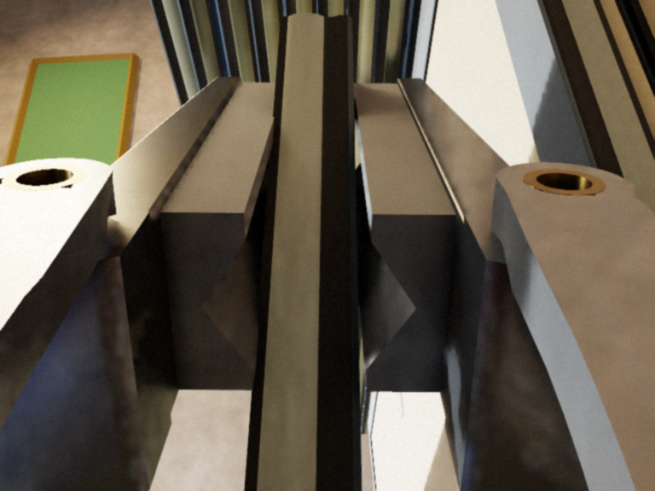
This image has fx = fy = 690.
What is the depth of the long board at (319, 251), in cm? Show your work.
Physical size ≈ 1.1 cm
Endpoints: (262, 251), (357, 251)
Apparent size = 357 - 262 = 95 px
Distance from the camera = focal length · physical size / apparent size = 690 · 1.1 / 95 = 8.0 cm
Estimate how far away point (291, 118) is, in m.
0.094
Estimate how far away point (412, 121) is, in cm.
9.3
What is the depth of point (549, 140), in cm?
12.4
